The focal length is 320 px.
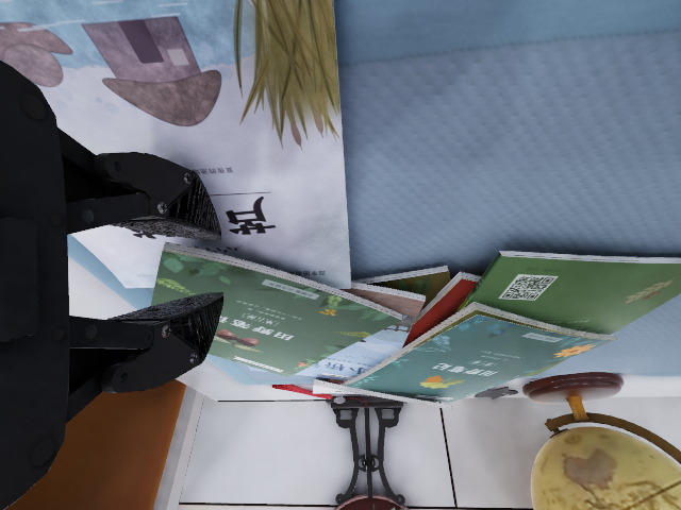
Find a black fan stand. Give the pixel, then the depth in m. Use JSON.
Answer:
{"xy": [379, 407], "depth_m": 0.608}

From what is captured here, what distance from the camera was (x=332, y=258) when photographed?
8.30 inches

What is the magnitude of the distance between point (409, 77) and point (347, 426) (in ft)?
2.004

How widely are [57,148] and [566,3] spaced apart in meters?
0.154

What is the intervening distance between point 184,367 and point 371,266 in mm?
141

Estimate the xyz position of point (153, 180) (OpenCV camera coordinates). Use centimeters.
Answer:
(-6.9, -2.8, 12.0)

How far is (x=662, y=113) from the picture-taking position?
0.139 metres

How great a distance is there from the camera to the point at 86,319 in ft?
0.292

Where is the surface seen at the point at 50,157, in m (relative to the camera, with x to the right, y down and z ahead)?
(-0.059, -0.020, 0.066)

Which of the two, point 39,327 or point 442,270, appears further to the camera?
point 442,270

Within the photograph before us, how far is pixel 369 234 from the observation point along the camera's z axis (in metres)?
0.208

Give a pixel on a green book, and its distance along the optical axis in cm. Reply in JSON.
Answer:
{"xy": [297, 338], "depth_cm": 29.5}

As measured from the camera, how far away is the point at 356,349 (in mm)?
313

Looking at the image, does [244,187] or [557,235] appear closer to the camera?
[244,187]

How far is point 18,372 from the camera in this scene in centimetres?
5.9

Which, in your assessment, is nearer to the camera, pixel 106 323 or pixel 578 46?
pixel 106 323

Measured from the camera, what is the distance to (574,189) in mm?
175

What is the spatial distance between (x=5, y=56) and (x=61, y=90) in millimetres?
16

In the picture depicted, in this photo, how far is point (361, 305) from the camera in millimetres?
231
